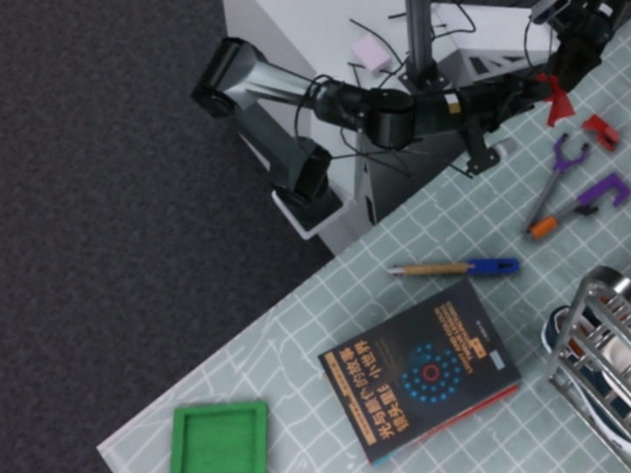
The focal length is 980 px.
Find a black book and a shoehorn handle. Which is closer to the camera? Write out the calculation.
Black book: pixel (438, 367), depth ≈ 147.4 cm
Shoehorn handle: pixel (491, 268), depth ≈ 162.5 cm
Comparison: 147.4 < 162.5
Closer to the camera: black book
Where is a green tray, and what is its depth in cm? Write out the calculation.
Location: (209, 456)
Edge pixels: (170, 448), (267, 448)
Span in pixels = 267 − 170 = 97 px
True span ≈ 15.0 cm
Depth = focal length × true span ÷ span in pixels = 980 × 15.0 ÷ 97 = 151.5 cm
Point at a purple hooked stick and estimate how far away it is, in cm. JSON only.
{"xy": [602, 188], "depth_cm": 168.1}
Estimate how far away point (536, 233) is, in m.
1.64
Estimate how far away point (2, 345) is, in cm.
236.5
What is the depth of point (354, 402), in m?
1.45
